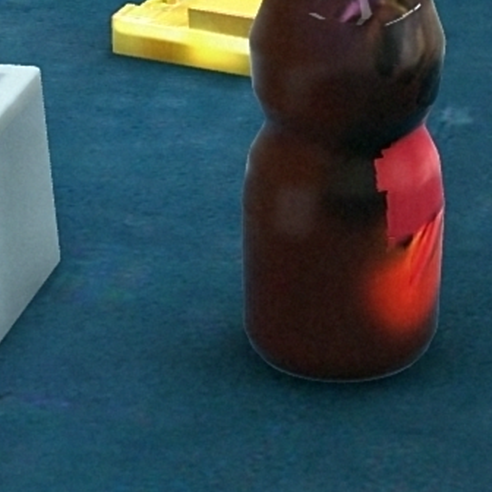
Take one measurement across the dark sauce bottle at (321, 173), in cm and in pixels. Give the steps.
Real size ≈ 5.2 cm
Edges: (244, 173), (440, 175)
Size in the image = √((440 - 244)² + (175 - 173)²) = 196 px
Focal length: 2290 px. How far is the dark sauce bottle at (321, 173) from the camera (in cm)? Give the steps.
Distance = focal length · real size / size in the image = 2290 · 5.2 / 196 = 60.8 cm
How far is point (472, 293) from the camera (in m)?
0.67
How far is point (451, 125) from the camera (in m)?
0.79
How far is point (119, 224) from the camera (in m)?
0.71
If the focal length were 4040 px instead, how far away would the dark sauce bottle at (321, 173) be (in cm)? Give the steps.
Distance = focal length · real size / size in the image = 4040 · 5.2 / 196 = 107.2 cm
